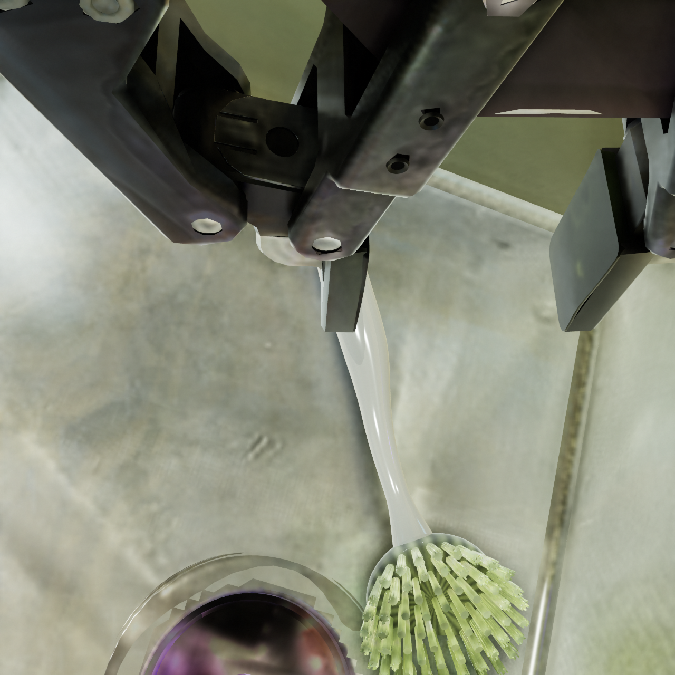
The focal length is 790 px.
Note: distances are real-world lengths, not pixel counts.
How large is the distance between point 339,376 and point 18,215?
159 mm

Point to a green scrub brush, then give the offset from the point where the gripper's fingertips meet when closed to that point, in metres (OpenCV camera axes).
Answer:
(416,582), offset (0.008, 0.110, 0.153)

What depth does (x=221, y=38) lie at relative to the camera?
1.140 feet

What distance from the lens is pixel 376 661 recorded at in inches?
12.62

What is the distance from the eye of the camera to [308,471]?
34.9cm

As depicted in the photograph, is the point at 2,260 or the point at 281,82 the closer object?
the point at 2,260

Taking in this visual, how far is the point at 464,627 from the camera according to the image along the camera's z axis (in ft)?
1.054

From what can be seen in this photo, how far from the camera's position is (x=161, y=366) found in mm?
346

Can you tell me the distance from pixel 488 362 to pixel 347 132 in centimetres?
29.5

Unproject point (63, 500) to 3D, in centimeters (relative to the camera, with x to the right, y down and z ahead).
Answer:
(-11.1, 6.6, 32.2)

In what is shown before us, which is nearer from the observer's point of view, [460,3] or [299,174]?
[460,3]

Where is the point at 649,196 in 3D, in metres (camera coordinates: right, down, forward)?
(0.047, -0.021, 0.119)

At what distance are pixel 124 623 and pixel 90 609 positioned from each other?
0.014 metres

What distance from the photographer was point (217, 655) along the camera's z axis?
1.109ft

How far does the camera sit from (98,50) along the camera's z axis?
83 mm

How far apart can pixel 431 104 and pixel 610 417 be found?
0.295 meters

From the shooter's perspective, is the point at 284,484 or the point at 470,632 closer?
the point at 470,632

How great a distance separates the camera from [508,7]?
0.243 ft
